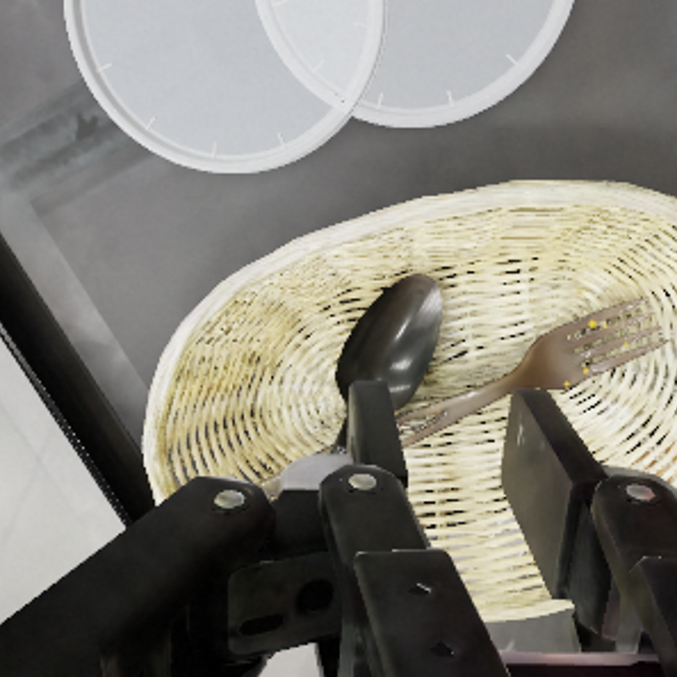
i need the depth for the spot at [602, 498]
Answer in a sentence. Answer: Its depth is about 122 millimeters.
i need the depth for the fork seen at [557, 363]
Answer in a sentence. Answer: Its depth is about 339 millimeters.
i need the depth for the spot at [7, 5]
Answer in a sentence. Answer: Its depth is about 315 millimeters.
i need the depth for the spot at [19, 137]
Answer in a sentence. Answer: Its depth is about 332 millimeters.
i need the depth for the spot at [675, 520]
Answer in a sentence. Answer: Its depth is about 116 millimeters.
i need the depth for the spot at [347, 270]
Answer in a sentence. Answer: Its depth is about 319 millimeters.
